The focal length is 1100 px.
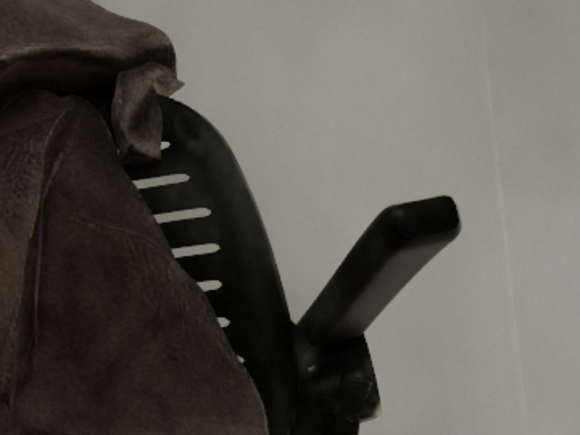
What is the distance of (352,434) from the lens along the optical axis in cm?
74.8

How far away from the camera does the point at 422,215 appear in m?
0.594

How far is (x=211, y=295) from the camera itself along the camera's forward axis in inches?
29.31

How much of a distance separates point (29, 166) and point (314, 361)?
0.751 ft

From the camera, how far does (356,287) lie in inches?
25.87

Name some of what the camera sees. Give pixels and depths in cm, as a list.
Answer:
- dark brown towel (107,311): 72.4 cm

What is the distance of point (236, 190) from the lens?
29.43 inches

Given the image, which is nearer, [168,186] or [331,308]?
[331,308]

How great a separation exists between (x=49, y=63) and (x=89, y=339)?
17.9 cm

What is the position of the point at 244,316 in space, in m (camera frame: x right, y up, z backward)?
(-0.031, -0.067, -0.737)

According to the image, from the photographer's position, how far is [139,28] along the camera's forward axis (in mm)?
763

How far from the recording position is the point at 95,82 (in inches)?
30.31

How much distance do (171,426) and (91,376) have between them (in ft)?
0.208

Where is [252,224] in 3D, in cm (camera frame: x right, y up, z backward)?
(-2.5, -0.5, -74.3)

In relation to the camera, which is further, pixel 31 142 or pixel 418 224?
pixel 31 142

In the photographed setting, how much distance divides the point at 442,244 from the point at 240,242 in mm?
176

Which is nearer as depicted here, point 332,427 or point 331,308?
point 331,308

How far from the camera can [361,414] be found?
0.749m
